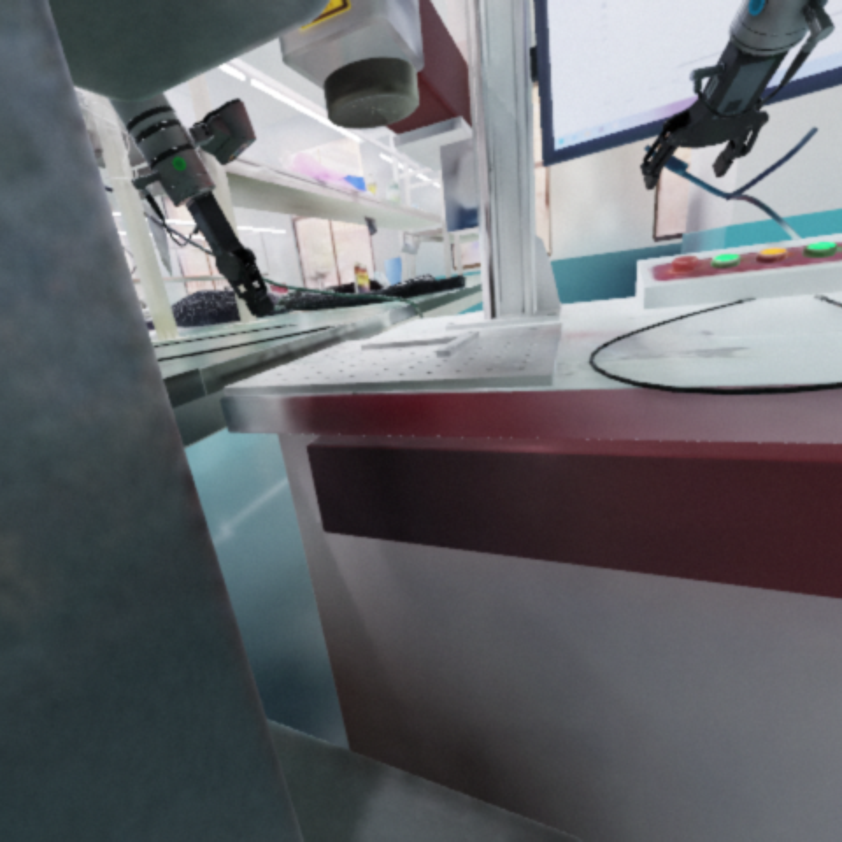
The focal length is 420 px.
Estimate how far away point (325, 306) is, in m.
1.17
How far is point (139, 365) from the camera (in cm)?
13.5
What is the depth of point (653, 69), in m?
0.51
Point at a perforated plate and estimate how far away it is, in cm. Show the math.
Pixel: (478, 360)
Endpoints: (238, 380), (557, 354)
Size in the image = √((557 − 238)² + (380 − 354)²) = 320 px
Physical size ≈ 31.7 cm
Depth = focal length × physical size ÷ size in the image = 420 × 31.7 ÷ 320 = 41.6 cm
